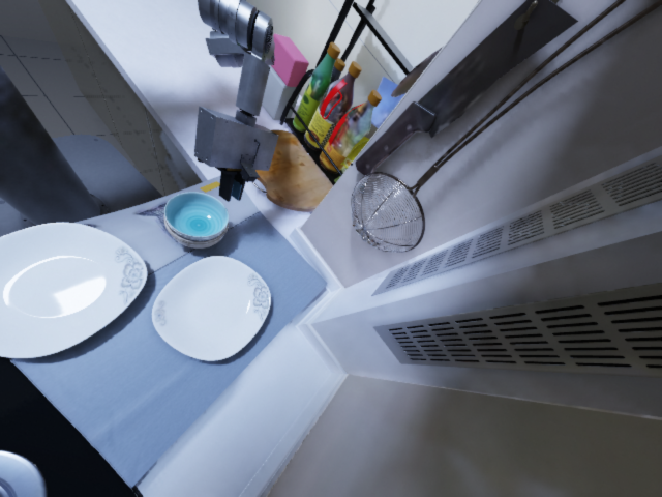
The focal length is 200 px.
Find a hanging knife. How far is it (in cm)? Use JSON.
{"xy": [551, 18], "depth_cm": 18.3}
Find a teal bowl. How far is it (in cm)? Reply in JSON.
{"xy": [196, 223], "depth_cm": 48.6}
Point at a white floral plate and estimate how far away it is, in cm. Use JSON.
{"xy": [57, 263], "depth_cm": 36.4}
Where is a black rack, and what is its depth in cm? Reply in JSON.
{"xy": [364, 12], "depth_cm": 60.8}
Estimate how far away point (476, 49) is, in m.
0.220
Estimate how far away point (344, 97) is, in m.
0.664
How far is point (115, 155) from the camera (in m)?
0.847
